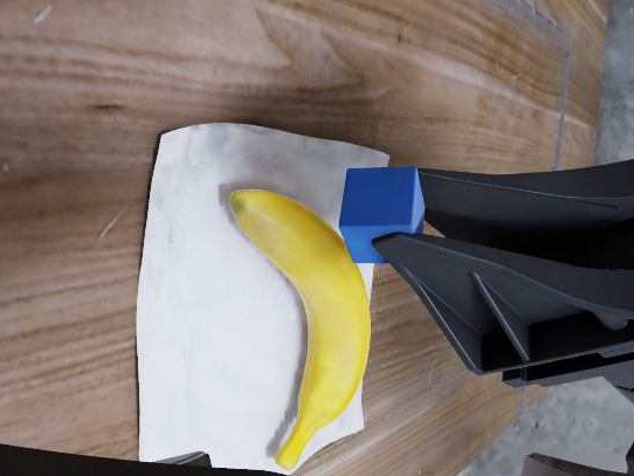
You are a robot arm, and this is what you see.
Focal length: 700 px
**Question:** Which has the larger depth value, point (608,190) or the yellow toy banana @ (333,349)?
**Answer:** yellow toy banana @ (333,349)

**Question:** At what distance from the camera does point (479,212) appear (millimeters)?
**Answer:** 267

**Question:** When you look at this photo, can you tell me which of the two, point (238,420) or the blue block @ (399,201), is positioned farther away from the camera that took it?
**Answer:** point (238,420)

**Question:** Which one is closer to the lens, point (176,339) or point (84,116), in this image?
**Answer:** point (84,116)

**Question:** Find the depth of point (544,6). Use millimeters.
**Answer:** 698

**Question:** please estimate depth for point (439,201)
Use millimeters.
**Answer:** 263

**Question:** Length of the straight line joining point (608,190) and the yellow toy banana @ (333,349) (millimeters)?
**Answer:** 186

